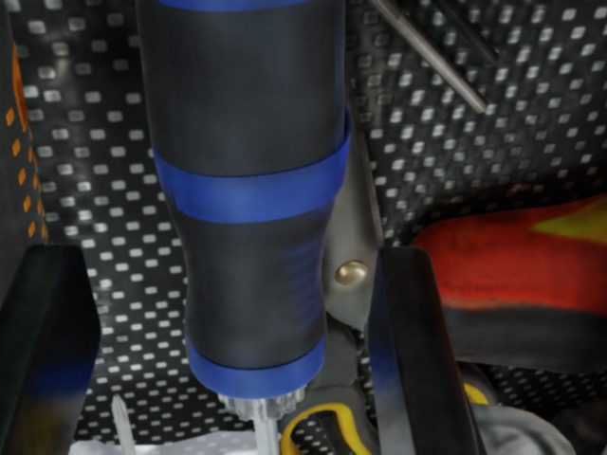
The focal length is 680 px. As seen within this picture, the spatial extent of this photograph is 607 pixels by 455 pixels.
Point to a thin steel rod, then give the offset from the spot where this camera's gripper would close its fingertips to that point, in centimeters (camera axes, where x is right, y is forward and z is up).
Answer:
(425, 46), offset (3.6, 3.2, 4.5)

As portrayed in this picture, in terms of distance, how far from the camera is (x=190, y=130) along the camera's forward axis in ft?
0.36

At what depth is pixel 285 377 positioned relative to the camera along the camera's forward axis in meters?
0.15

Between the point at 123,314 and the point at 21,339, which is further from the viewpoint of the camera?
the point at 123,314

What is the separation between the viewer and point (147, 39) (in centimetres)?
10.5

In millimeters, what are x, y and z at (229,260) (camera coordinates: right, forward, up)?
(-14, 130, -6)

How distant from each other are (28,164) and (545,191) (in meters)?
0.13

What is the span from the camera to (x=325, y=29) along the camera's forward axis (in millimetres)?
104

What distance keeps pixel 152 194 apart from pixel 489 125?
8.1 cm

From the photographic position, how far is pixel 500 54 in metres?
0.15

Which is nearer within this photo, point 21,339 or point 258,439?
point 21,339

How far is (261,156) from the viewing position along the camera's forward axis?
0.11 meters

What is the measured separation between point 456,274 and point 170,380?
0.09 m

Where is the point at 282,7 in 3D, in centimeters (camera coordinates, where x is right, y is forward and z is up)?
(-0.3, 9.8, 3.2)

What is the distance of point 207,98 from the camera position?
106mm

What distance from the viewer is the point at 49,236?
15.9cm

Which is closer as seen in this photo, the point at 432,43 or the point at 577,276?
the point at 432,43

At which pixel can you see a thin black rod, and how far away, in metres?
(450, 10), 0.136 metres
